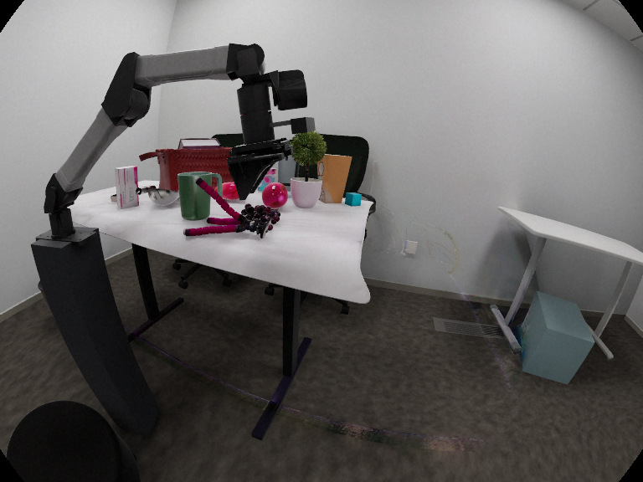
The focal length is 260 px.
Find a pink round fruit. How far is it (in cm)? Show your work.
Position in the image: (276, 194)
Edge pixels: (275, 182), (275, 208)
Apparent size = 208 - 182 = 26 px
True size ≈ 7.5 cm
Depth = focal length × true size / apparent size = 260 × 7.5 / 26 = 75.0 cm
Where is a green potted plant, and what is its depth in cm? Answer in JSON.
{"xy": [306, 149], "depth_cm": 72.9}
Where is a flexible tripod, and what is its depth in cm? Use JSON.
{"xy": [246, 224], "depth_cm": 51.2}
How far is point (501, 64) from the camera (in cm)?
115.9
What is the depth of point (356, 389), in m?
0.977
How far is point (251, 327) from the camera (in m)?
1.309
